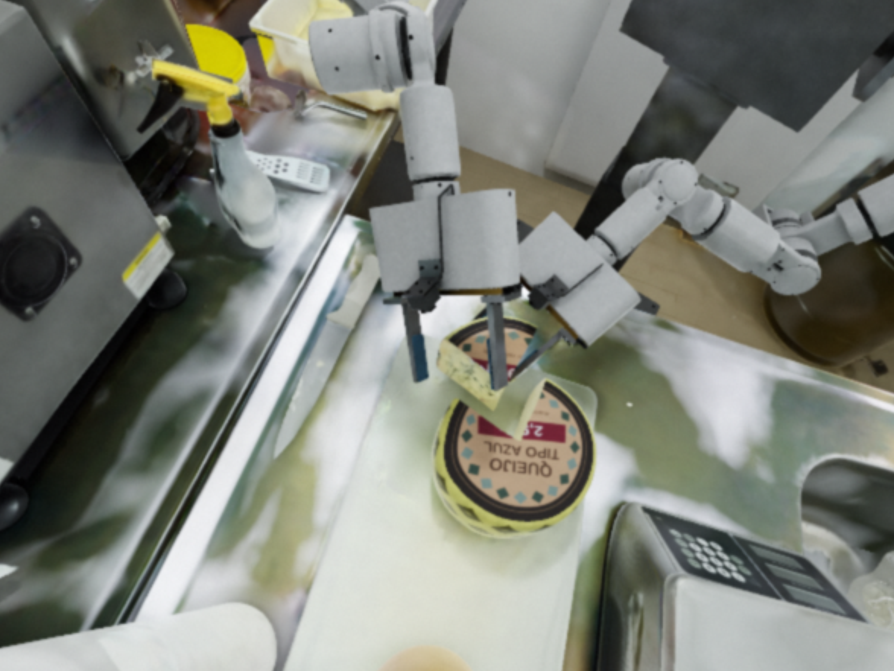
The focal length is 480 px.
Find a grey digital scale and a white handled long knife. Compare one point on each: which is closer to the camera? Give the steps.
Grey digital scale: at (633, 621), depth ~ 53.7 cm
White handled long knife: at (351, 302), depth ~ 71.4 cm
Comparison: 53.7 < 71.4
Closer to the camera: grey digital scale
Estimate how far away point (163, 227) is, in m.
0.621
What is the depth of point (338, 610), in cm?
54.1
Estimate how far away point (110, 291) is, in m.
0.553
